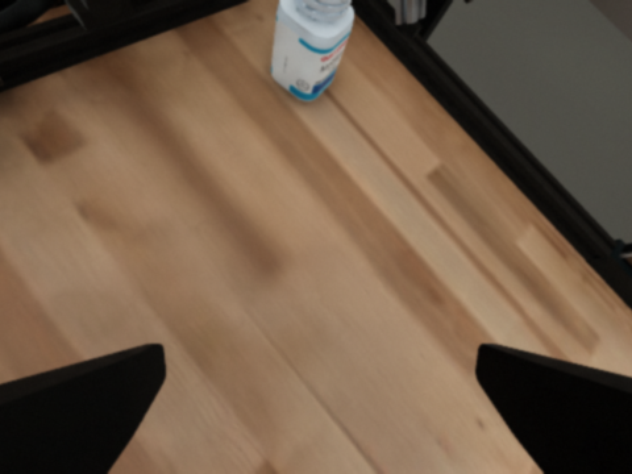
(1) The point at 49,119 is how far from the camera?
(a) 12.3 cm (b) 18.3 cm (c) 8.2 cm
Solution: b
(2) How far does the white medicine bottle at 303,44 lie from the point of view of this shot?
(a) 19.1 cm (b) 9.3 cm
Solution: a
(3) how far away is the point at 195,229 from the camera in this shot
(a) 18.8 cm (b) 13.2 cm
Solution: a
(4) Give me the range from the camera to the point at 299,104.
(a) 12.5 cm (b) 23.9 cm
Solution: b
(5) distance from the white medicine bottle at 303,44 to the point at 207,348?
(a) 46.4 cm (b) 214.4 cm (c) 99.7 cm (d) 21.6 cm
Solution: d
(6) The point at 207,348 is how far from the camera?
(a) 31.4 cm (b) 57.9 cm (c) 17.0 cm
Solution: c
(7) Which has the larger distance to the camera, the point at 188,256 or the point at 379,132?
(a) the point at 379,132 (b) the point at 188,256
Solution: a
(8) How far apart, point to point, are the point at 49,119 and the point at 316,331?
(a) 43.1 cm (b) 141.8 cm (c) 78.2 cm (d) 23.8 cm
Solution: d
